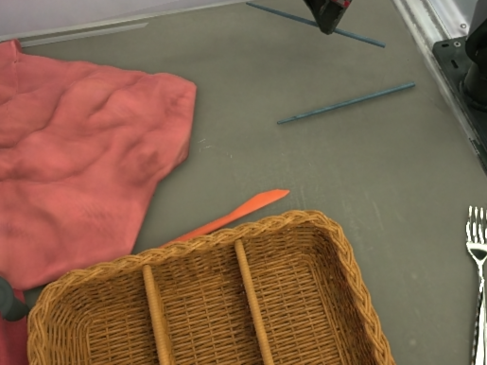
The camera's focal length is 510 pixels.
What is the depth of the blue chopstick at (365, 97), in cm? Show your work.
Real size ≈ 19.5 cm
Edge pixels: (277, 123), (414, 83)
Size in pixels = sqrt((414 - 277)^2 + (123 - 83)^2) = 143 px
Distance = focal length * real size / size in pixels = 510 * 19.5 / 143 = 69.5 cm
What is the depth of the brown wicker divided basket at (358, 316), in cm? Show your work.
Real size ≈ 29.7 cm
Edge pixels: (44, 287), (366, 287)
Size in pixels = 366 - 44 = 322 px
Distance = focal length * real size / size in pixels = 510 * 29.7 / 322 = 47.0 cm
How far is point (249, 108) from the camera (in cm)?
66.9
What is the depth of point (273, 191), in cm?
60.2
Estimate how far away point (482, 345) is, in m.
0.508
